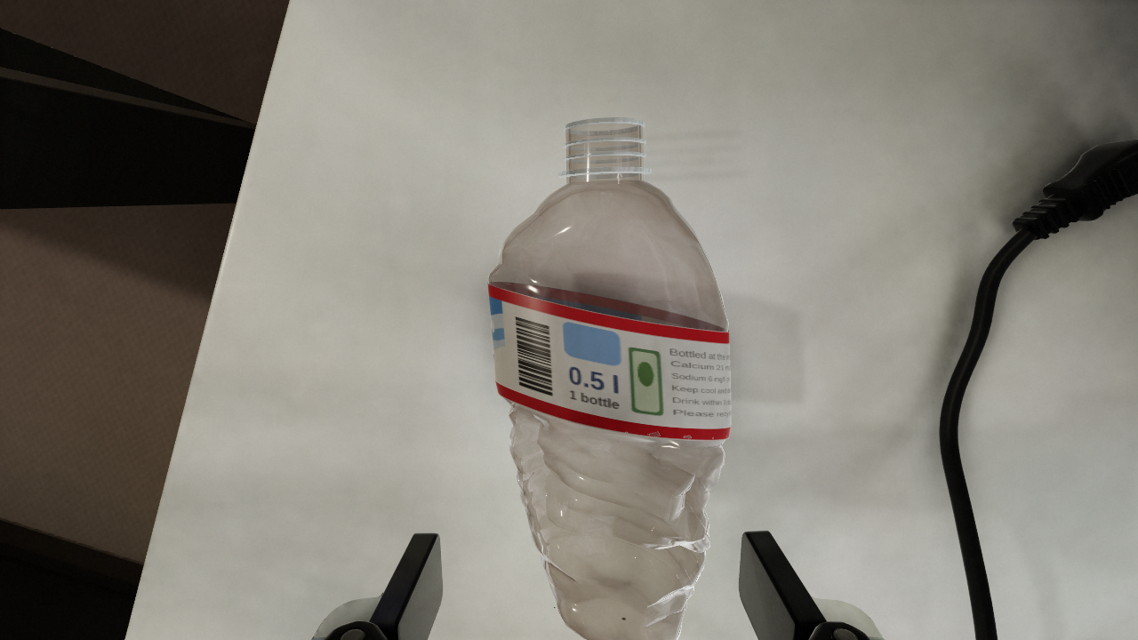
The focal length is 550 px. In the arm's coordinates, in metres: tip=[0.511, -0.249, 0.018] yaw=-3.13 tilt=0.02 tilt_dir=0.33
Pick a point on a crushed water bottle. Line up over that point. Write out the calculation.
Crushed water bottle: at (619, 449)
Going straight down, the gripper lands at: (587, 512)
Gap right in the picture ≈ 0.010 m
Gap up in the picture ≈ 0.022 m
Picture right, in the arm's axes = (cos(yaw), sin(yaw)) = (cos(-3.13), sin(-3.13)) = (-1.000, -0.012)
Picture up, in the arm's axes = (-sin(yaw), cos(yaw)) = (0.012, -1.000)
Move = gap right * picture right + gap up * picture up = 0.010 * (-1.000, -0.012) + 0.022 * (0.012, -1.000) = (-0.010, -0.022) m
Goal = tip + move = (0.511, -0.249) + (-0.010, -0.022) = (0.501, -0.271) m
Length of the move = sqrt((-0.010)^2 + (-0.022)^2) = 0.024 m
Lined up to begin with (within 0.02 m)? 0.024 >= 0.02, so no
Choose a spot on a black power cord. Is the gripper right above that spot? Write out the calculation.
Black power cord: at (1087, 182)
Going straight down, the gripper lands at: (587, 512)
Gap right in the picture ≈ 0.171 m
Gap up in the picture ≈ 0.107 m
Picture right, in the arm's axes = (cos(yaw), sin(yaw)) = (cos(-3.13), sin(-3.13)) = (-1.000, -0.012)
Picture up, in the arm's axes = (-sin(yaw), cos(yaw)) = (0.012, -1.000)
Move = gap right * picture right + gap up * picture up = 0.171 * (-1.000, -0.012) + 0.107 * (0.012, -1.000) = (-0.170, -0.109) m
Goal = tip + move = (0.511, -0.249) + (-0.170, -0.109) = (0.341, -0.358) m
Length of the move = sqrt((-0.170)^2 + (-0.109)^2) = 0.202 m
Lined up (within 0.02 m)? 0.202 >= 0.02, so no
